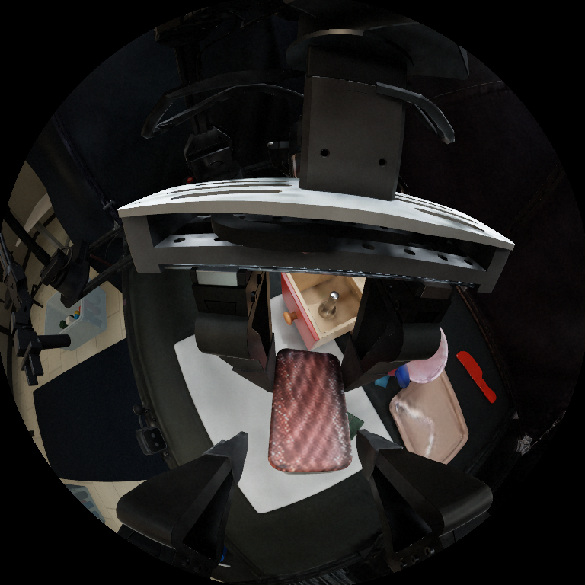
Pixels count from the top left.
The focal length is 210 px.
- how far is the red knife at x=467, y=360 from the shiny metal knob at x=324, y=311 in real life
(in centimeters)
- 36.4 cm
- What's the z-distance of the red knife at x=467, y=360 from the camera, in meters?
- 0.330 m
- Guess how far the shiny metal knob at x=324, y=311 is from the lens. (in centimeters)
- 34.3 cm
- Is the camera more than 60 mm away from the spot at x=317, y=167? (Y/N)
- N
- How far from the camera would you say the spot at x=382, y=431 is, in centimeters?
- 27.8 cm
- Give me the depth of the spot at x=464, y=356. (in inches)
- 13.2 in
